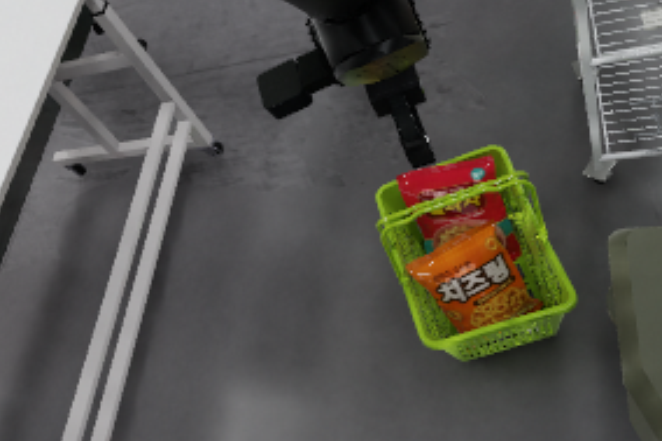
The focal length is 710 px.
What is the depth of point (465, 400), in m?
1.273
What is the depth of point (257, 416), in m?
1.428
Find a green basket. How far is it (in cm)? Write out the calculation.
Pixel: (495, 332)
Edge pixels: (403, 285), (544, 229)
Size in pixels = sqrt((544 - 403)^2 + (285 - 229)^2) = 152 px
Actual size ≈ 25.1 cm
Depth = focal length * actual size / size in pixels = 710 * 25.1 / 152 = 117.2 cm
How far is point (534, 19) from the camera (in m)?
1.678
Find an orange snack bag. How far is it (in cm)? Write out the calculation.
Pixel: (453, 274)
Edge pixels: (440, 306), (512, 263)
Size in pixels = sqrt((512 - 440)^2 + (306 - 263)^2) = 84 px
Actual size ≈ 14.6 cm
Depth = focal length * actual size / size in pixels = 710 * 14.6 / 84 = 123.4 cm
